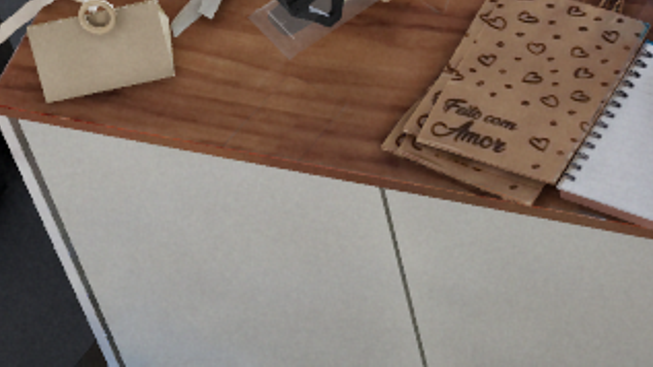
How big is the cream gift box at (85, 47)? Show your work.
Actual size ≈ 12.9 cm
Opposite edges: (35, 58), (168, 30)
Size in the image = √((168 − 35)² + (58 − 30)²) = 136 px
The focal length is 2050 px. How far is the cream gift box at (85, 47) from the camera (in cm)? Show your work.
Distance = focal length × actual size ÷ size in the image = 2050 × 12.9 ÷ 136 = 194.4 cm
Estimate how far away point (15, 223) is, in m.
2.707
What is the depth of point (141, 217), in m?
2.036
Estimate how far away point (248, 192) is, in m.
1.928
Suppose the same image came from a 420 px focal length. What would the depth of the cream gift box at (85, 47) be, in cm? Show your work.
Distance = focal length × actual size ÷ size in the image = 420 × 12.9 ÷ 136 = 39.8 cm
